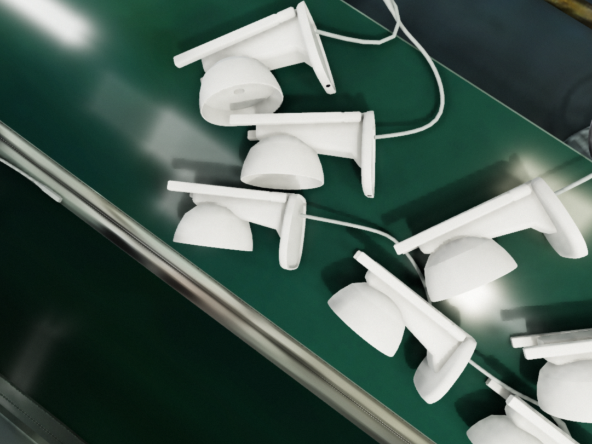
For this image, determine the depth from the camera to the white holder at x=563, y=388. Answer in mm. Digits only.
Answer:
362
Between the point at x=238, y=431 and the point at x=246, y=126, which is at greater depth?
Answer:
point at x=238, y=431
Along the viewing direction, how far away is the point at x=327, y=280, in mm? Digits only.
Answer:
472
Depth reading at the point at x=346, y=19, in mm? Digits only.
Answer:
420
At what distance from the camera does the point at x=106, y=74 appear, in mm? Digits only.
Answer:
500
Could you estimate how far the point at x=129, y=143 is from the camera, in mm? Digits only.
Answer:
507
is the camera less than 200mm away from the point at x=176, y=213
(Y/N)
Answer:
N
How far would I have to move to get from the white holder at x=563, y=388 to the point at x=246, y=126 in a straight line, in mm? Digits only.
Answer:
430
